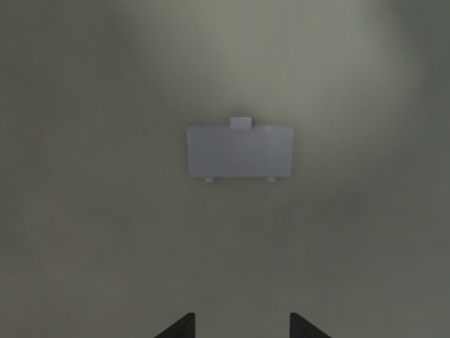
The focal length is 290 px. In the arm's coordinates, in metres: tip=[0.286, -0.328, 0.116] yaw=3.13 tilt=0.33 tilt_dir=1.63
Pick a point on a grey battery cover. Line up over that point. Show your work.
Grey battery cover: pixel (205, 143)
Spot straight below the gripper: (240, 229)
Gap right in the picture ~ -0.019 m
Gap up in the picture ~ 0.059 m
Picture right, in the arm's axes = (cos(yaw), sin(yaw)) = (cos(3.13), sin(3.13)) = (-1.000, 0.012)
Picture up, in the arm's axes = (-sin(yaw), cos(yaw)) = (-0.012, -1.000)
Move = gap right * picture right + gap up * picture up = -0.019 * (-1.000, 0.012) + 0.059 * (-0.012, -1.000) = (0.018, -0.059) m
New position = tip + move = (0.286, -0.328) + (0.018, -0.059) = (0.304, -0.387) m
Length of the move = sqrt(0.018**2 + (-0.059)**2) = 0.062 m
Lined up to begin with (within 0.02 m)? 0.062 >= 0.02, so no
